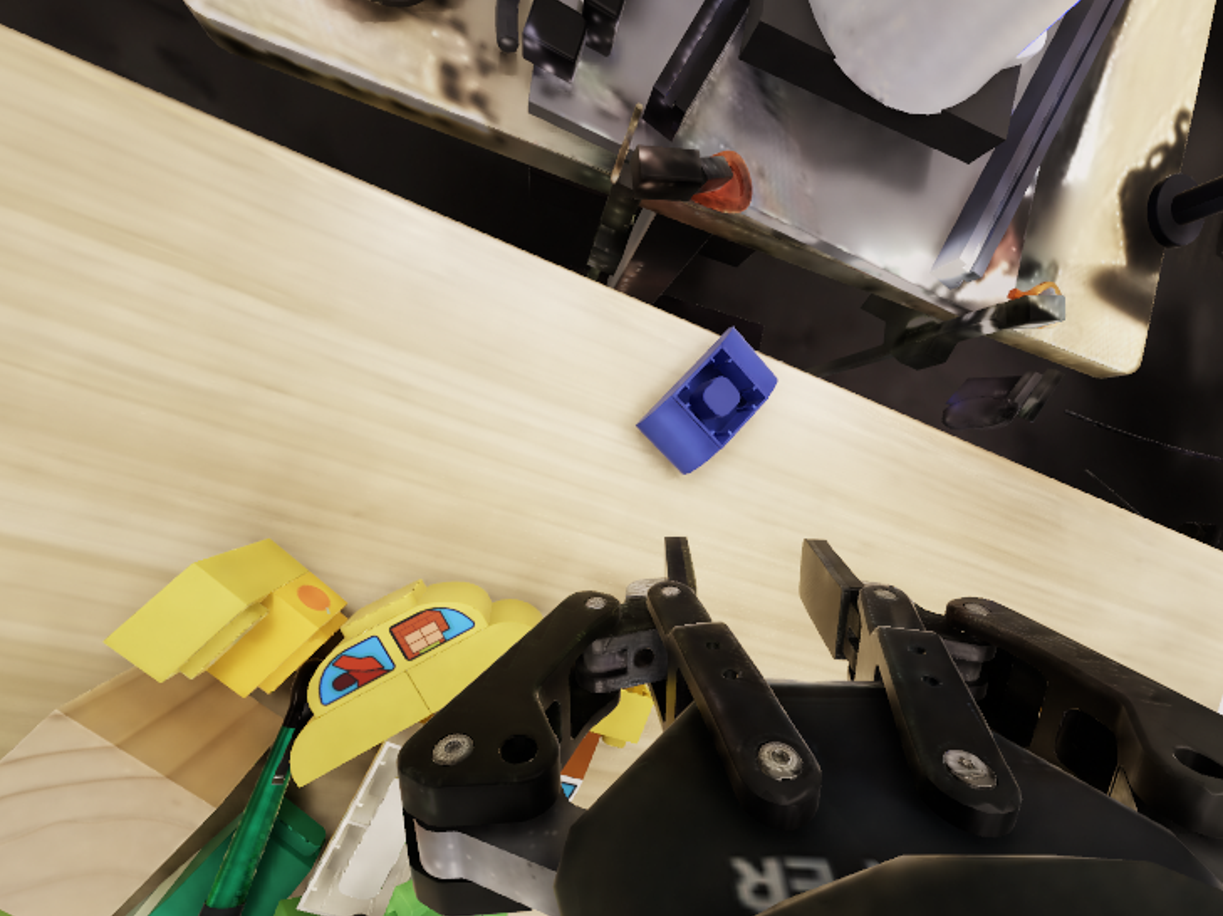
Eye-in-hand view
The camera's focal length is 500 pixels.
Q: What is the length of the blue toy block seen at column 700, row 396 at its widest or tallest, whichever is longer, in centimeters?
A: Approximately 6 cm
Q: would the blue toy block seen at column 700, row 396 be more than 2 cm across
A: Yes
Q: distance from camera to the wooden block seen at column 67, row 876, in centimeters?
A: Approximately 14 cm
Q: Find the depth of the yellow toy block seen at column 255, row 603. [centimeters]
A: Approximately 16 cm
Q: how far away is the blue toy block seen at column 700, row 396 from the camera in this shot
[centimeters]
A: Approximately 21 cm
